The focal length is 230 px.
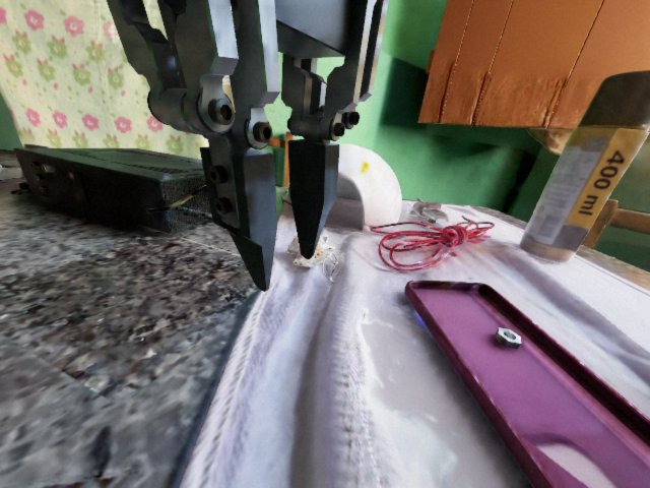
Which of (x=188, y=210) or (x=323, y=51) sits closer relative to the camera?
(x=323, y=51)

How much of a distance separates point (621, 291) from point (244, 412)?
39.8cm

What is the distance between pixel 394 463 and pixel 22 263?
0.305 meters

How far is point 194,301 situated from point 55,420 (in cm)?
8.4

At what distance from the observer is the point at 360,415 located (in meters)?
0.106

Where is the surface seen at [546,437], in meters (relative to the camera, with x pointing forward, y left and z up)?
(0.110, -0.104, -0.091)

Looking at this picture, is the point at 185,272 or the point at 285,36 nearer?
the point at 285,36

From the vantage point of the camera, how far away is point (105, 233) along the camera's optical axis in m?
0.258

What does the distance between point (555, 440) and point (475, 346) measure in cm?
5.4

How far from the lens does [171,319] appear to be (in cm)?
15.7

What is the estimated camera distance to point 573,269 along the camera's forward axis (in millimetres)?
300

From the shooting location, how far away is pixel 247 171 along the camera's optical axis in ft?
0.223

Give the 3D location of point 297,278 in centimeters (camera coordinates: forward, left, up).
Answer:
(21.6, 2.6, -3.1)

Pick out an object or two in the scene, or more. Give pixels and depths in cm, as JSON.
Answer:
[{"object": "red cord", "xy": [449, 240], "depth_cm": 29.7}, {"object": "spray can", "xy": [559, 218], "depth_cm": 30.0}, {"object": "crumpled scrap", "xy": [293, 248], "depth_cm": 24.0}, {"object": "hex nut", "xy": [503, 337], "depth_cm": 16.0}]

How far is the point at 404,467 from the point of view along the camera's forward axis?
97mm

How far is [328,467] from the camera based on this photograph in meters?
0.082

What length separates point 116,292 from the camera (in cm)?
17.6

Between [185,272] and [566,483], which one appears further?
[185,272]
